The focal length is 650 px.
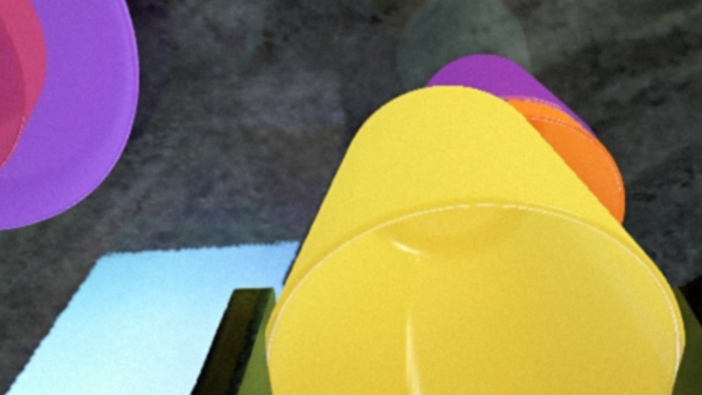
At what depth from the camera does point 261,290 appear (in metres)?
0.119

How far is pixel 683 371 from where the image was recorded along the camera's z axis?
0.362 ft

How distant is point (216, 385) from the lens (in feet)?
0.325

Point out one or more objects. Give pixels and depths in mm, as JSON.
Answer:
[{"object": "yellow cup", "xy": [507, 364], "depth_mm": 160}]

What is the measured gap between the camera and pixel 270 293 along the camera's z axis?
11.8cm

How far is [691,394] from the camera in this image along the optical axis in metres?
0.107

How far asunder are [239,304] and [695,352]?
0.079 m

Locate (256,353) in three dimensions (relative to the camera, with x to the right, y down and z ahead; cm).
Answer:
(-1.5, 2.6, 10.8)

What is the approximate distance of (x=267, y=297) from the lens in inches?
4.59

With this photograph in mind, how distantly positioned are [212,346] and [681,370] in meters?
0.081

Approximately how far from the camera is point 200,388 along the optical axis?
99mm

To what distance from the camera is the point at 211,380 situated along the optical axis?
10.0 cm

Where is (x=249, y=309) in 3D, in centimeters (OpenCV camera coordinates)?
(-1.7, 1.9, 11.4)
